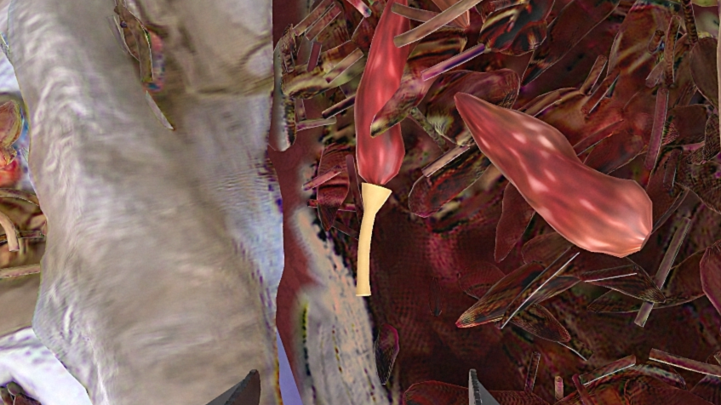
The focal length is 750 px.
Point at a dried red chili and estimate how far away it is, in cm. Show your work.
Position in the image: (572, 199)
Opposite edges: (462, 118), (646, 240)
Apparent span = √((646 - 462)² + (240 - 118)²) = 221 px
True span ≈ 6.8 cm
Depth = focal length · true span / apparent span = 750 · 6.8 / 221 = 23.1 cm
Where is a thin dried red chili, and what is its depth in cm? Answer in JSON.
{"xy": [389, 151], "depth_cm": 24.6}
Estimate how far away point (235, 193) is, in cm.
23.1
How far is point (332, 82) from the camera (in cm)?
26.4
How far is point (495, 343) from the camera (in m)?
0.29
